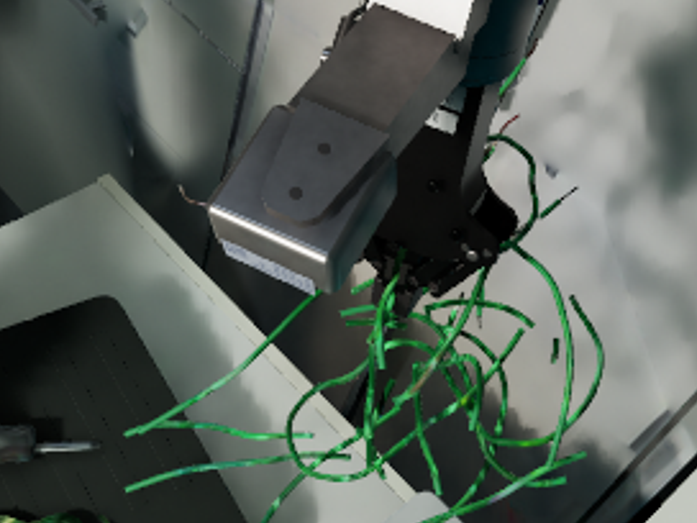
1. From where the camera stands, is pixel x=67, y=121 or pixel x=618, y=455 closer?
pixel x=618, y=455
2. Identify the one closer to the camera: pixel x=257, y=301 or pixel x=618, y=385.
pixel x=618, y=385
3. What's the length of the vector from pixel x=603, y=490 to pixel x=98, y=501?
approx. 19.4 inches
4. Estimate, in the real 3D scene, the distance from pixel x=659, y=91 to pixel x=257, y=301.
approx. 24.1 inches
5. Depth reading at pixel x=659, y=91?
approx. 29.8 inches
6. what depth is pixel x=98, y=501 at
approx. 26.9 inches
7. What's the as-the-crow-flies distance from pixel x=618, y=385 to pixel x=67, y=121?
approx. 32.3 inches
